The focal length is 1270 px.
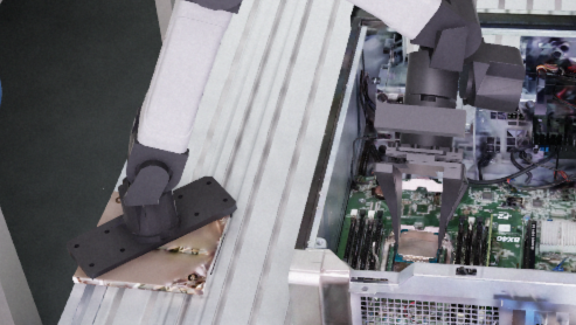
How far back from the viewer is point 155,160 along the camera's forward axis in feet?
4.613

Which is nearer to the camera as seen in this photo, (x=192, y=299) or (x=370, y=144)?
(x=192, y=299)

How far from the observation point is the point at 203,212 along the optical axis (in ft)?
4.974

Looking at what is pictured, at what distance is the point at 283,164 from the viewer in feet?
5.268

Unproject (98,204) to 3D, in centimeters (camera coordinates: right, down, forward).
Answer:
(-42.6, 9.3, 286.5)

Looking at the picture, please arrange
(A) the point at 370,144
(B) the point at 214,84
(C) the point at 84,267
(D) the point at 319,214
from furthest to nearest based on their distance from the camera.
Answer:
(B) the point at 214,84
(A) the point at 370,144
(C) the point at 84,267
(D) the point at 319,214

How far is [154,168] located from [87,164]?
1612mm

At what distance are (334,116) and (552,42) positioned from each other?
29.2 cm

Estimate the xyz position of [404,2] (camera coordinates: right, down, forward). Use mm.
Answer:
(118, -161, 1285)

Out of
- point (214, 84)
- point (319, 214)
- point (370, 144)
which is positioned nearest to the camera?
point (319, 214)

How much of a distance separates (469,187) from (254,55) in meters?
0.426

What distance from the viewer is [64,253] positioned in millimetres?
2744

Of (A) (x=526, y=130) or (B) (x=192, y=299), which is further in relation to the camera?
(A) (x=526, y=130)

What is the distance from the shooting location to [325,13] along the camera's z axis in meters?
1.861

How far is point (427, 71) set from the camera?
1352 millimetres

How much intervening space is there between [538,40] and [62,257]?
1496mm

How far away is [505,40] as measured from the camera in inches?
69.85

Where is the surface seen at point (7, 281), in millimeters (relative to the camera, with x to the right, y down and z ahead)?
(-508, 215, 2305)

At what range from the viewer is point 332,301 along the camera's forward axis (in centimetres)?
122.9

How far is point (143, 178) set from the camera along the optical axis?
141.1cm

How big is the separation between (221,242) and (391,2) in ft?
1.246

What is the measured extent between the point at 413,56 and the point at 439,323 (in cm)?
28.6

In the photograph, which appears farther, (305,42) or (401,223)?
(305,42)
